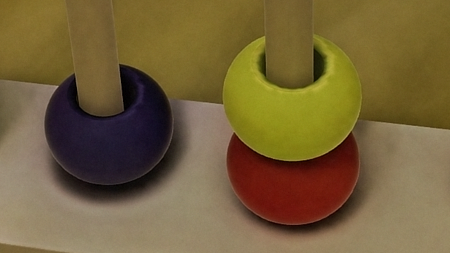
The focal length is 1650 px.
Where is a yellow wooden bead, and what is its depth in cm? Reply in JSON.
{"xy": [263, 121], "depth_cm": 32.9}
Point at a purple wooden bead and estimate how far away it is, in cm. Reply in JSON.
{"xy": [102, 139], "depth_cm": 35.2}
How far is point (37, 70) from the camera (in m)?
0.417
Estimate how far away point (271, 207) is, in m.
0.344
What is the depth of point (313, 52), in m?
0.338
